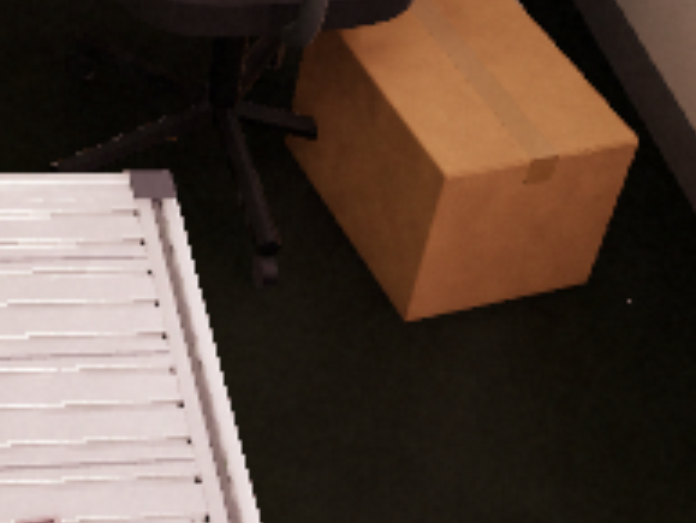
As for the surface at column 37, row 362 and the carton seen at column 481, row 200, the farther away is the carton seen at column 481, row 200.
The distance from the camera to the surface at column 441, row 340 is 2.71 m.
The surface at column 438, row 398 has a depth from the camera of 2.62 m.
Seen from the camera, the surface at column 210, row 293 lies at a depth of 2.70 m.
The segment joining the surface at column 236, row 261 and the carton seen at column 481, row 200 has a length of 0.42 m.
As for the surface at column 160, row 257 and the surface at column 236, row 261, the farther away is the surface at column 236, row 261.
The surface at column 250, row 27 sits 2.48 m from the camera.
